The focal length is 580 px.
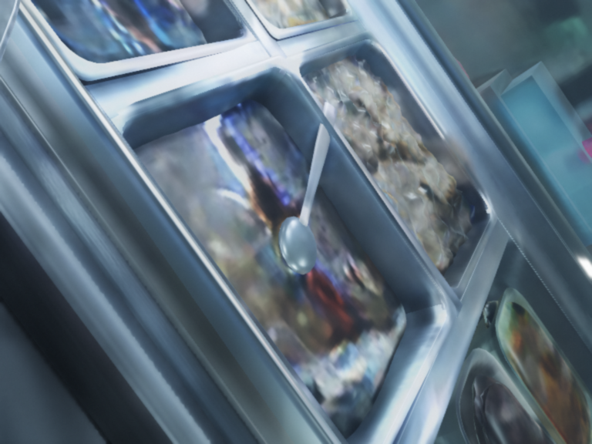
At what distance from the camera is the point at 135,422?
1.213 feet

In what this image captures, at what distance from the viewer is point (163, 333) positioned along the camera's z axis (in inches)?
14.11

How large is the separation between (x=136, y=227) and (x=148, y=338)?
0.08 metres

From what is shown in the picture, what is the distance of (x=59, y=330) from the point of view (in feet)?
1.21

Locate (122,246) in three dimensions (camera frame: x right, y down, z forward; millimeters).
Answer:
(-101, 14, 338)

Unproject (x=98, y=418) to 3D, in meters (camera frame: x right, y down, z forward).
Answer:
(-0.129, 0.128, 0.380)

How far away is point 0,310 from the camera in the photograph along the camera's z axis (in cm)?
38.1

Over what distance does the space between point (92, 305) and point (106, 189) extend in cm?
7.8

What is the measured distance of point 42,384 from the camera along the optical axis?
0.38m

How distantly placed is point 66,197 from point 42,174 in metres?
0.03

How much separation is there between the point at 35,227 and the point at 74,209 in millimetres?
32

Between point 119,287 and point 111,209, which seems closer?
point 111,209

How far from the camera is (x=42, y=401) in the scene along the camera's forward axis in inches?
14.66

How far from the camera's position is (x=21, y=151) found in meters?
0.36

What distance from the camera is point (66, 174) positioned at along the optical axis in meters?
0.34

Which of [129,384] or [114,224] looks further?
[129,384]

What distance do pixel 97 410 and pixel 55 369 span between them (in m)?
0.04

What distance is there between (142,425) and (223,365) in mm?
74

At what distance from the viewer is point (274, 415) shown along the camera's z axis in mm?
349

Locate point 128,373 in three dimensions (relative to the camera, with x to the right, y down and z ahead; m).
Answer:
(-0.105, 0.095, 0.364)

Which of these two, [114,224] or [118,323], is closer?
[114,224]
